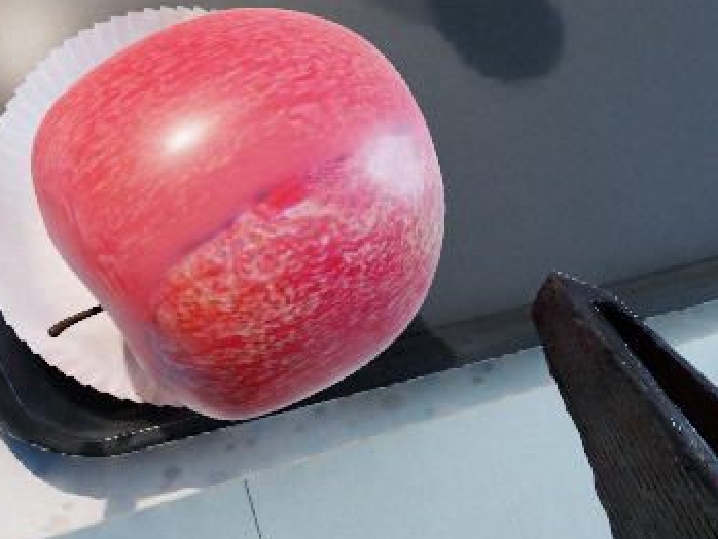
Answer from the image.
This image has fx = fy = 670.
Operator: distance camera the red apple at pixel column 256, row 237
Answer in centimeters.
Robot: 10.2 centimeters
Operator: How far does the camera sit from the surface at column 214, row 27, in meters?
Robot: 0.115 meters
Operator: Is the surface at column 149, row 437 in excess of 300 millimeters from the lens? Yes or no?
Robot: no
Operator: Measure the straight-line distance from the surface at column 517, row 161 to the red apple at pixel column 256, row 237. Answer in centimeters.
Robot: 12.1 centimeters
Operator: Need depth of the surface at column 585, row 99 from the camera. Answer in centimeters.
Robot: 21.4 centimeters
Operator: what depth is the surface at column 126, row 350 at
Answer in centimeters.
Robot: 16.6 centimeters
